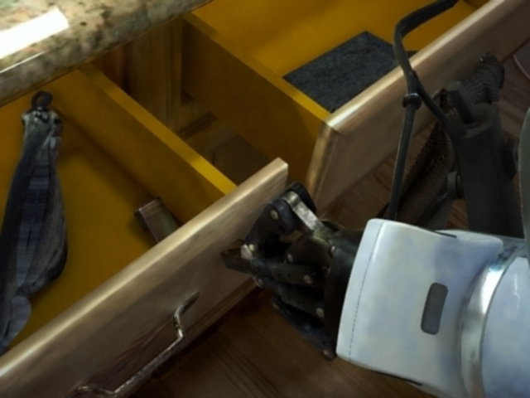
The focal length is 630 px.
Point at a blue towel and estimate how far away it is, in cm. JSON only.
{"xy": [28, 241], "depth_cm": 47.3}
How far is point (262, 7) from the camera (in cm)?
78.5
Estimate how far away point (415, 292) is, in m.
0.27
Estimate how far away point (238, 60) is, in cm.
58.8
